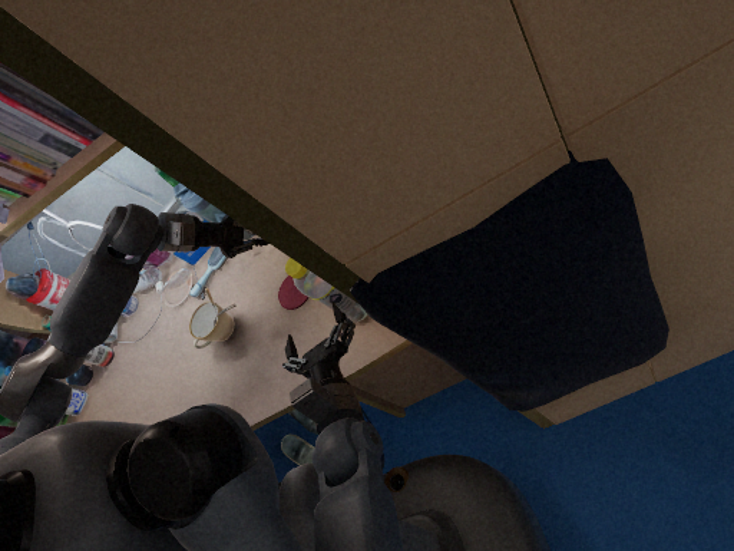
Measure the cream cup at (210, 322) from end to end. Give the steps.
True size ~ 10.2 cm
Opposite edges: (189, 330), (230, 315)
Size in the image = sqrt((230 - 189)**2 + (330 - 315)**2) = 44 px
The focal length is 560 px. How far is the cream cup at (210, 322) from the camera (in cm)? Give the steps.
Distance = focal length * true size / size in the image = 560 * 10.2 / 44 = 129.8 cm
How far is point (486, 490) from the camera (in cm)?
138.3
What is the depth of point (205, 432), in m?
0.58
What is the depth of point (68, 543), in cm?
55.4
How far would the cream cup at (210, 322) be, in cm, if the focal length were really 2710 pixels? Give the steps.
Distance = focal length * true size / size in the image = 2710 * 10.2 / 44 = 628.2 cm
